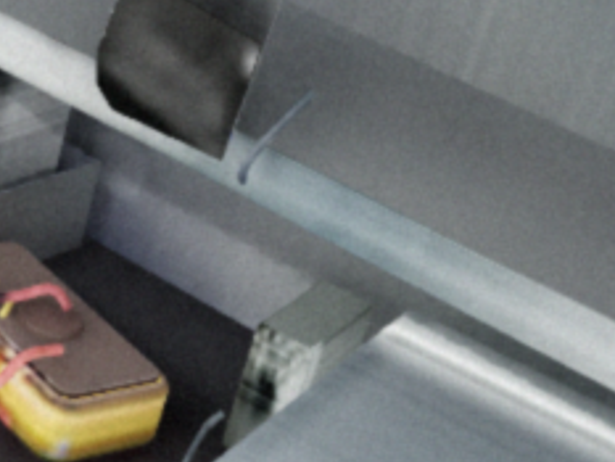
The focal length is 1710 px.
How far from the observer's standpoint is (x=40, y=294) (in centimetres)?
100.9

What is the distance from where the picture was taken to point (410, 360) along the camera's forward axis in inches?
39.03

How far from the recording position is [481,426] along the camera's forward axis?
94.8 cm

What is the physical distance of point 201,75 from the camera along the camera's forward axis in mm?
875

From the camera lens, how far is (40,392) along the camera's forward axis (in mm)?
959

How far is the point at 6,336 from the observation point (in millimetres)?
989

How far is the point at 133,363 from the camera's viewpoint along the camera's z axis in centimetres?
100.6

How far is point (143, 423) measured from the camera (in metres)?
1.00

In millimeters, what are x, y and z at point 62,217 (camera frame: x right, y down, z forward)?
(-172, -10, 1190)

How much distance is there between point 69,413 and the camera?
95.3cm
